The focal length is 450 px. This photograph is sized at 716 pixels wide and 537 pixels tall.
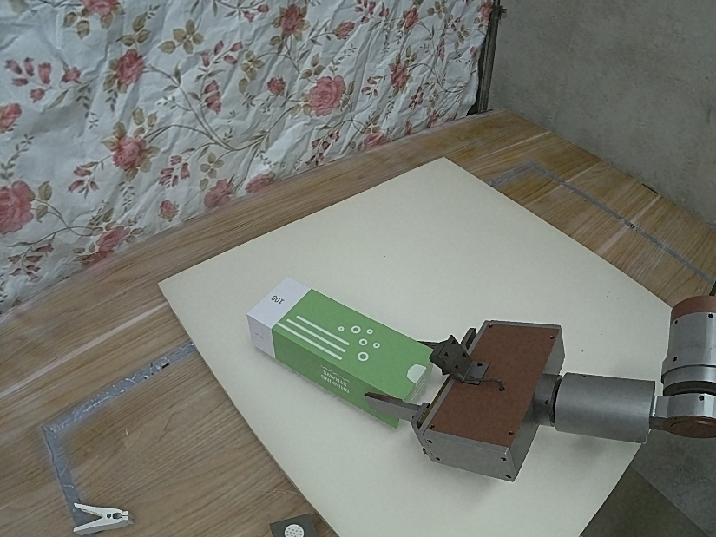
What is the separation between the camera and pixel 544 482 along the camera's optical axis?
426mm

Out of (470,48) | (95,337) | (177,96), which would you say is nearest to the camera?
(95,337)

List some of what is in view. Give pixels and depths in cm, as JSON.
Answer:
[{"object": "white clip", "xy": [123, 520], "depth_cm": 37.5}, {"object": "black packet", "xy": [299, 536], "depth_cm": 36.3}, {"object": "green package", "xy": [304, 317], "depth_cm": 49.7}]

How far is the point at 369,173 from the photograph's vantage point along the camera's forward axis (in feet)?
2.921

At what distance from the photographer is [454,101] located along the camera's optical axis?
3.622ft

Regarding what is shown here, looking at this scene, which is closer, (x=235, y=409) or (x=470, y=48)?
(x=235, y=409)

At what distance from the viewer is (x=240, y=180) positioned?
0.812 metres

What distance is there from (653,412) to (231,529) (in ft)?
1.339

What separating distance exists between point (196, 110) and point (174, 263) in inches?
9.60

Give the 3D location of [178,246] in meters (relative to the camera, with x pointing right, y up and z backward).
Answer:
(-0.300, 0.038, -0.713)

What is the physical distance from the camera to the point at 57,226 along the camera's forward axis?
0.569m

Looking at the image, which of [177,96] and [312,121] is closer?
[177,96]

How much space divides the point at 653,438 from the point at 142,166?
1.555 meters

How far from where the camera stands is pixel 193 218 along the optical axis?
770mm

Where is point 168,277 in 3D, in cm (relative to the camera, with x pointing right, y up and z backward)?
(-29.5, -1.2, -66.0)

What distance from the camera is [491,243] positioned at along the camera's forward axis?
722 mm

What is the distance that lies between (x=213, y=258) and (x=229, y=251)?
0.097 feet

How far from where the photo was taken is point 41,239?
1.835 ft
